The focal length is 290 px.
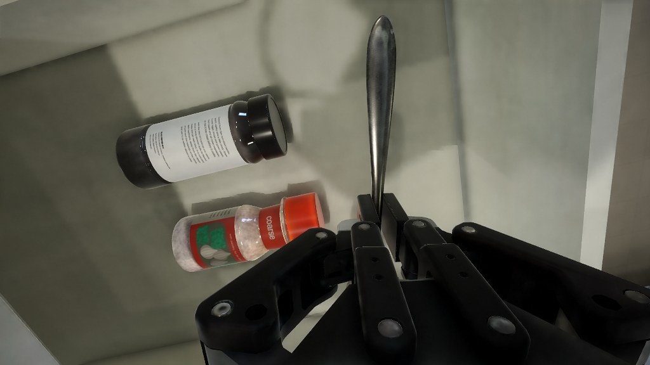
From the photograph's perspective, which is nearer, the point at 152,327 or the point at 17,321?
the point at 17,321

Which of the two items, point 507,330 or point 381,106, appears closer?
point 507,330

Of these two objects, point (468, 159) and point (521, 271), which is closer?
point (521, 271)

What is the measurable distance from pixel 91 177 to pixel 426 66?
0.282m

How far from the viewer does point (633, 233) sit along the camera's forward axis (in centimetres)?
113.2

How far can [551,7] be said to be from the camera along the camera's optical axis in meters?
0.118

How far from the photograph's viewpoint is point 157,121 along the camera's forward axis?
226 millimetres

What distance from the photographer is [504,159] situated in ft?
0.588

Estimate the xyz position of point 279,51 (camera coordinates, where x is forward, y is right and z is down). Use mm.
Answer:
(208, -32, -94)

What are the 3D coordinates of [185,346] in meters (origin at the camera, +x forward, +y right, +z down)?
(0.310, -0.148, 0.174)

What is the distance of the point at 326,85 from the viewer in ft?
0.713

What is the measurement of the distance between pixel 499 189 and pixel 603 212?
2.66 inches

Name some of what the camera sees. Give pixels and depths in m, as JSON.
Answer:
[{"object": "red capped spice jar", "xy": [216, 229], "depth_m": 0.217}, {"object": "metal spoon", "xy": [384, 61], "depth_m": 0.134}, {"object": "black capped spice jar", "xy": [232, 132], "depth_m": 0.186}]

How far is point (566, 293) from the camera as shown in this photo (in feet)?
0.279

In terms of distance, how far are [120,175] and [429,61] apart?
26.1 centimetres

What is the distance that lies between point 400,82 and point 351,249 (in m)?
0.150

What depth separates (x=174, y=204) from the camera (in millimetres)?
253

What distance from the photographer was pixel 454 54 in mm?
212
